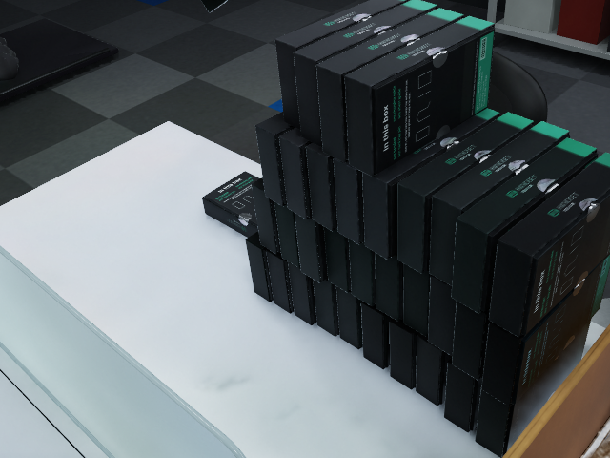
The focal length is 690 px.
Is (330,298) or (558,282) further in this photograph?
(330,298)

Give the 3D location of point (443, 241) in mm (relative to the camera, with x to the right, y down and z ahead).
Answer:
(146, 14, 725)

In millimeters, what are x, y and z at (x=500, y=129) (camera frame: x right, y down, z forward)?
(226, -115, 795)

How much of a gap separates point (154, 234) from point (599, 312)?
1071 mm

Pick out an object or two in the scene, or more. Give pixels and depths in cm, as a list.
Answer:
- black box (557, 279): 67.9 cm
- stacked box (378, 120): 69.8 cm

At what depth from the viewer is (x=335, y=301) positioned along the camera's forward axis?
0.952 metres

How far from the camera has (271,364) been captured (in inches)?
38.05

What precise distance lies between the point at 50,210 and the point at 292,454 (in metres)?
0.723

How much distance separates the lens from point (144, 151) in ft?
4.780

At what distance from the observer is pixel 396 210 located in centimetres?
75.5

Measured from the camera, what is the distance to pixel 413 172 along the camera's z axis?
29.43 inches

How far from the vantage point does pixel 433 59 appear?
71.7 cm

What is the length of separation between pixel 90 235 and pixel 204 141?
1.133 feet

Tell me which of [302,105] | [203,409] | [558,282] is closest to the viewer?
[558,282]

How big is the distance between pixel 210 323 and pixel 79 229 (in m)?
0.369

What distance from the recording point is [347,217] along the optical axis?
809 mm

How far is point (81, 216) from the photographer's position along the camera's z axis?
50.74 inches
